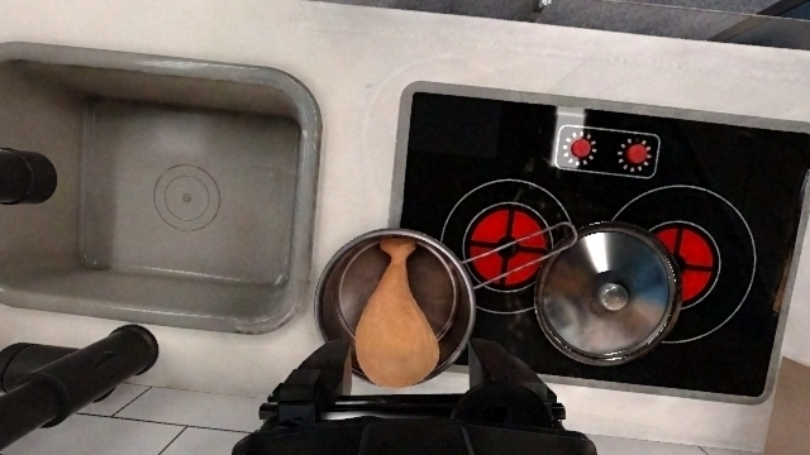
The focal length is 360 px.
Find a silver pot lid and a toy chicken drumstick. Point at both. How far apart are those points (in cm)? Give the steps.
Silver pot lid: pixel (619, 286), depth: about 23.3 cm
Toy chicken drumstick: pixel (405, 344), depth: about 19.8 cm
Gap in the image plane: about 14.1 cm
Depth gap = 23.3 - 19.8 = 3.5 cm
Total distance = sqrt(gap in the image plane^2 + depth gap^2) = sqrt(14.1^2 + 3.5^2) = 14.5 cm
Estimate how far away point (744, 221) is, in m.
0.241
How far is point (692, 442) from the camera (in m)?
0.259
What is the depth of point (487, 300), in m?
0.248
